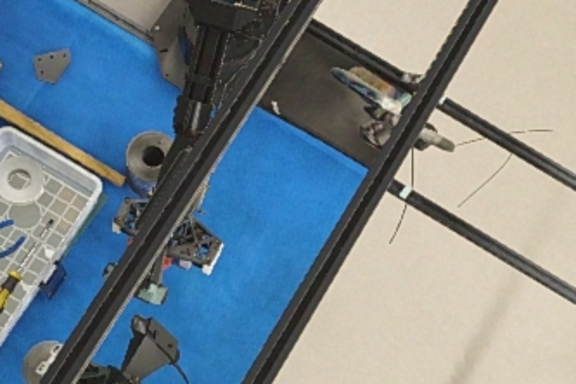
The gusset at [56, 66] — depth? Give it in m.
2.0
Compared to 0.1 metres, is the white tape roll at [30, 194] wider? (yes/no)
no
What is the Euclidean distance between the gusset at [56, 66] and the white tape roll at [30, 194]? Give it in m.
0.2
